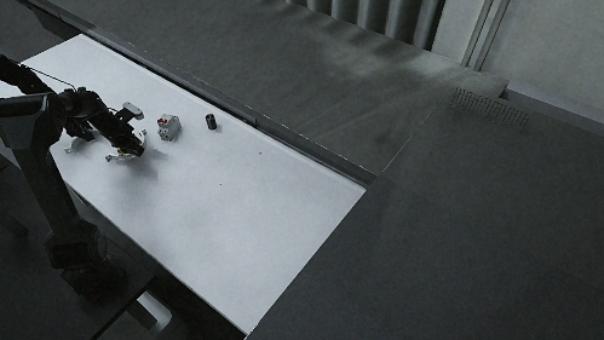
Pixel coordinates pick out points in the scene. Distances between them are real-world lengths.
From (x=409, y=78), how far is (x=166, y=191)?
0.85 metres

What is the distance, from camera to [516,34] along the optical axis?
1.12m

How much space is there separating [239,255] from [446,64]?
948 millimetres

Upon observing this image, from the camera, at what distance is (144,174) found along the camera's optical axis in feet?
3.53

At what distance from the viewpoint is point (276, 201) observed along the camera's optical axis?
1003mm

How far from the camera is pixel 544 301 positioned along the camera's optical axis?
0.71m

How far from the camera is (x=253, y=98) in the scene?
3.774 feet

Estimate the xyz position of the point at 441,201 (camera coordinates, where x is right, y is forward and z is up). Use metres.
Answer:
(0.343, 0.878, -0.079)

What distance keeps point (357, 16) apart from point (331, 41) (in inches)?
7.83

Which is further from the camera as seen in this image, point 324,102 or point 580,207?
point 324,102

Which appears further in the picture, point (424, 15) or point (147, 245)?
point (424, 15)

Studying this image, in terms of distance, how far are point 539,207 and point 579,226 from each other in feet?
0.30

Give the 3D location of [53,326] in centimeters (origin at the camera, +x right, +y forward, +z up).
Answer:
(-54.4, 77.7, -34.3)

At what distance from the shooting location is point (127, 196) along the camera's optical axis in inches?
40.36

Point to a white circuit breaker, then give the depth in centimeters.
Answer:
(171, 127), 115.2 centimeters

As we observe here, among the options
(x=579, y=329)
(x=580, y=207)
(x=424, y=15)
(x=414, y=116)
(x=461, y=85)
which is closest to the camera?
(x=579, y=329)

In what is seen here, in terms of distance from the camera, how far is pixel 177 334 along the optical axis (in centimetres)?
128.6

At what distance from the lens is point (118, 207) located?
3.284 feet
